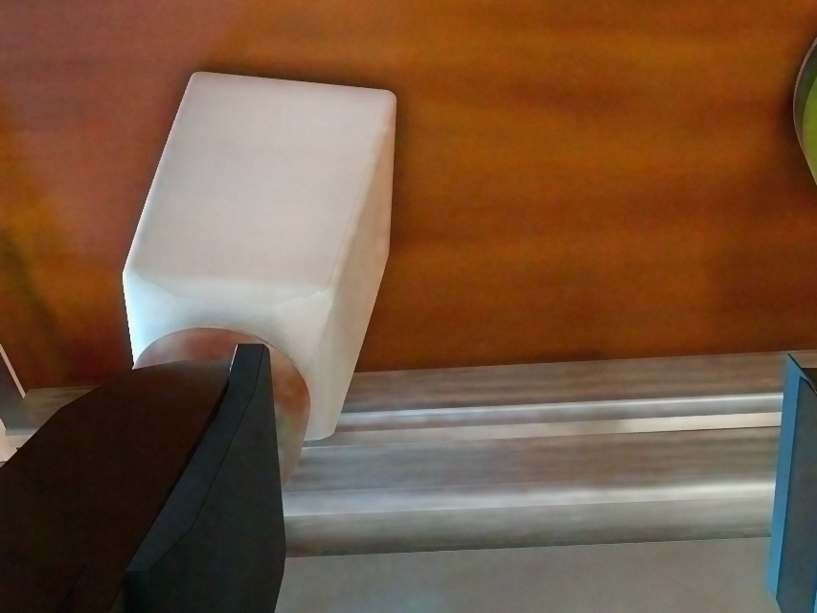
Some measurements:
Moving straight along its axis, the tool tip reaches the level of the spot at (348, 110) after 84mm.
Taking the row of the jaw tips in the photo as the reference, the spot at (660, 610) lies below it.
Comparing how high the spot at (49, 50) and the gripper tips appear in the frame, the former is higher.
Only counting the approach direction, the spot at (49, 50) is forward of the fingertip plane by 92mm.
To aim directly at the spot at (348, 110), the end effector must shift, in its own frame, up.
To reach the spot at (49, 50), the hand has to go left.
